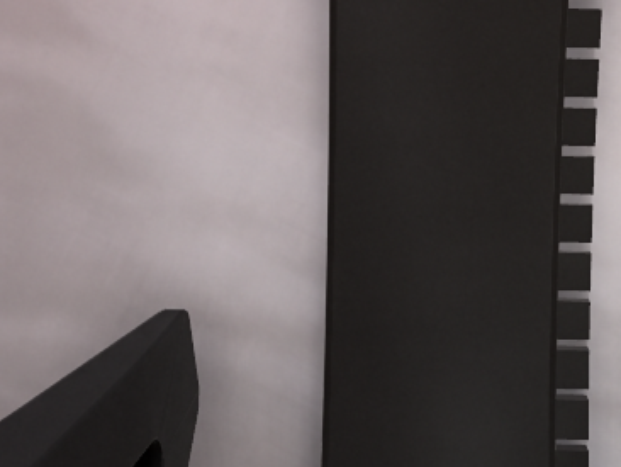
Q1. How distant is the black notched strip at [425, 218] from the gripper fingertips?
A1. approx 1.7 cm

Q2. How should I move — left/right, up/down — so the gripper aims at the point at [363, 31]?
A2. 0.9 cm left and 3.1 cm up, then it's aligned.

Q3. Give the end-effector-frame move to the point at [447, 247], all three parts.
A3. 0.2 cm right, 0.6 cm up and 1.3 cm forward from the fingertips.

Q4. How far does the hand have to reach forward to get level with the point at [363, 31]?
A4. The point at [363, 31]: 2.2 cm.

